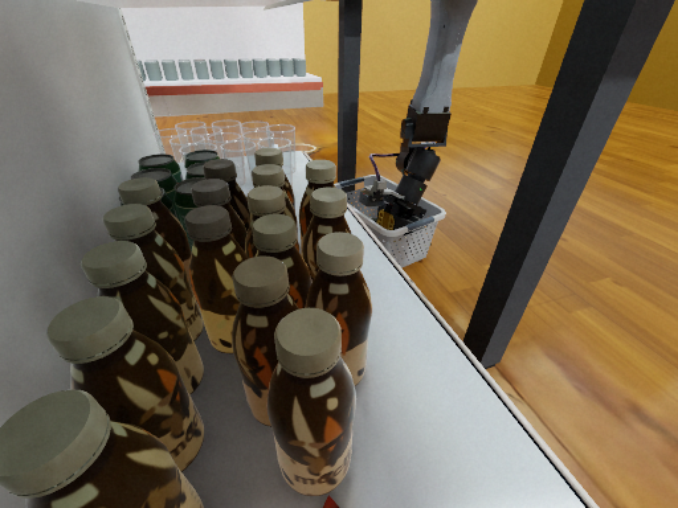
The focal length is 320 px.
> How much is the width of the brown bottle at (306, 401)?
54 millimetres
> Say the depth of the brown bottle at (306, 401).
171 millimetres
